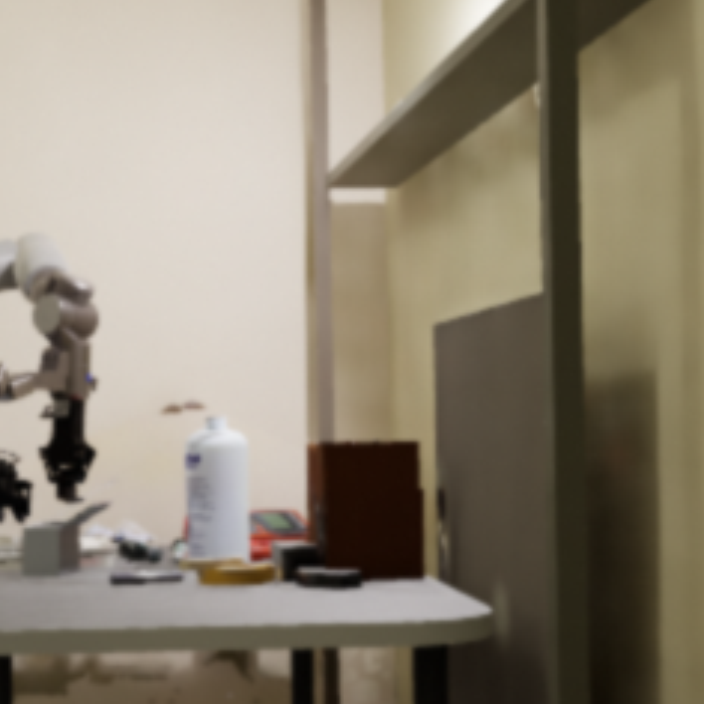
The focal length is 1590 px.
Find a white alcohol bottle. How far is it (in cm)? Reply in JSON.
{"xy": [204, 454], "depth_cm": 220.1}
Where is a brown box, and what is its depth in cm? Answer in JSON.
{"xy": [350, 481], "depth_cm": 201.3}
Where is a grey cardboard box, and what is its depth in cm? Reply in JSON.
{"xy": [49, 556], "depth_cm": 216.8}
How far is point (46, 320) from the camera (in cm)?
232.1
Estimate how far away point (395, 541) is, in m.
2.016
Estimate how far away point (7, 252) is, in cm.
259.7
